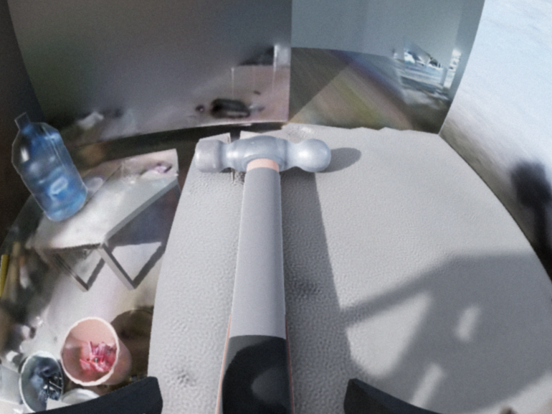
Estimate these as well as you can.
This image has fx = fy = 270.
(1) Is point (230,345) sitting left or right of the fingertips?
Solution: I'm going with left.
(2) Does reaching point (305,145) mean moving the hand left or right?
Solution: Right, no doubt.
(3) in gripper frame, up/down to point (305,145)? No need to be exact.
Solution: Just 11 centimetres up.
